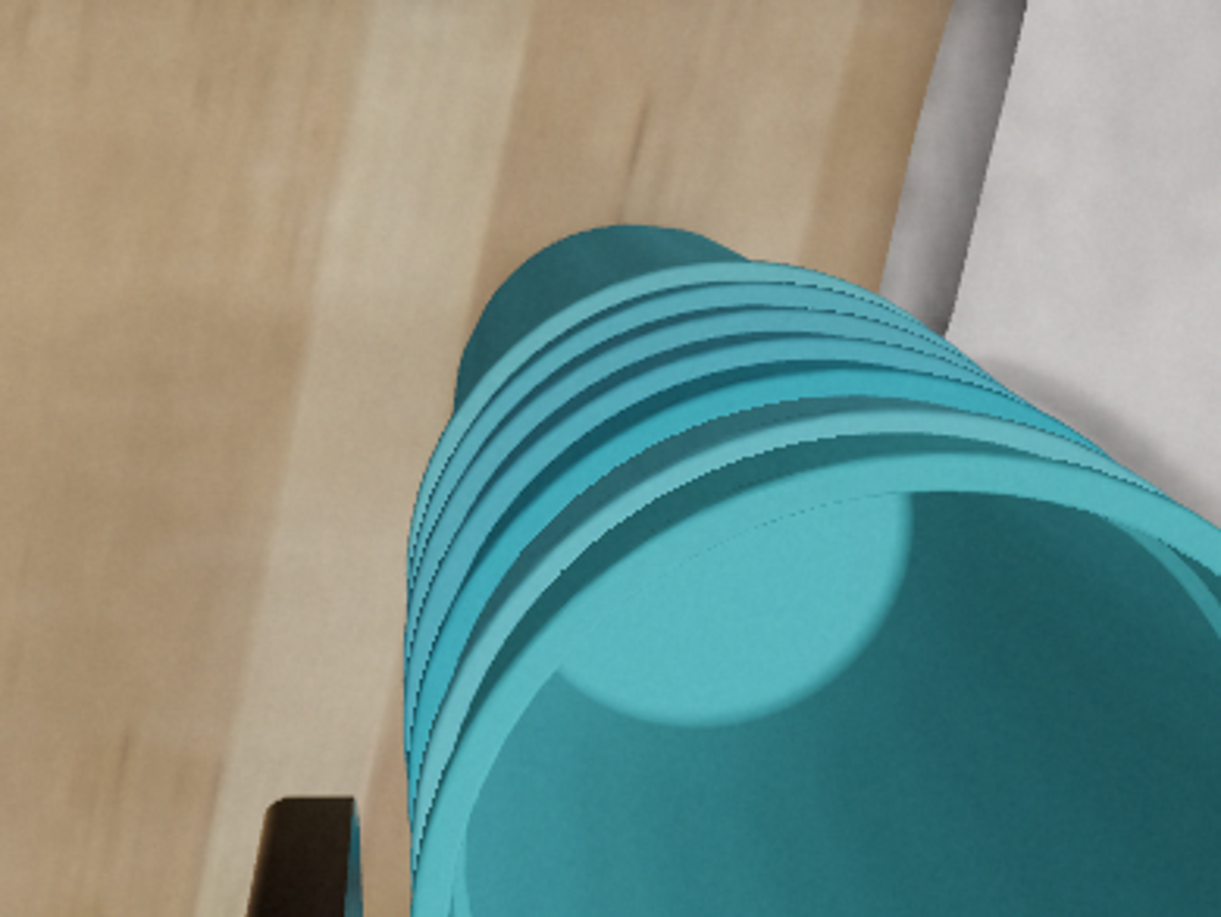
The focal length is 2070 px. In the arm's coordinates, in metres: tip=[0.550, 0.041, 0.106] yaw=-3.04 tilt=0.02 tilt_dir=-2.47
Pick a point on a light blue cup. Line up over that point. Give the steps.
Light blue cup: pixel (499, 552)
Going straight down, the gripper lands at: (687, 523)
Error right in the image ≈ -0.028 m
Error up in the image ≈ 0.020 m
Image right, in the arm's axes = (cos(yaw), sin(yaw)) = (cos(-3.04), sin(-3.04)) = (-0.995, -0.101)
Image up, in the arm's axes = (-sin(yaw), cos(yaw)) = (0.101, -0.995)
Move = error right × image right + error up × image up = -0.028 × (-0.995, -0.101) + 0.020 × (0.101, -0.995) = (0.030, -0.017) m
Goal = tip + move = (0.550, 0.041) + (0.030, -0.017) = (0.580, 0.024) m
Length of the move = √(0.030² + (-0.017)²) = 0.034 m
Lined up already (within 0.02 m)? 0.034 ≥ 0.02, so no
